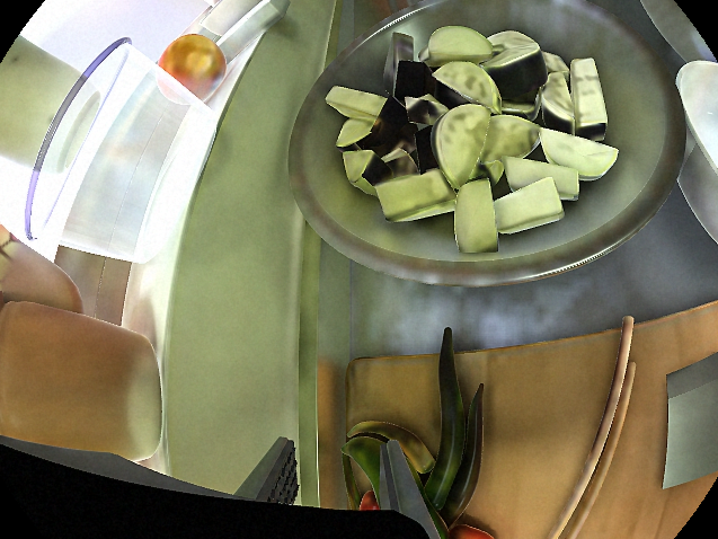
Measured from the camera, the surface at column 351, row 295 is 216 mm away.
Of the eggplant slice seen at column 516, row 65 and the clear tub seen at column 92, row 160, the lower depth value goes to the clear tub.
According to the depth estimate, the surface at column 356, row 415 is 166 mm from the camera.
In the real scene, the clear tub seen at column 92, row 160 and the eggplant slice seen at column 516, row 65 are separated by 241 mm, point to point.
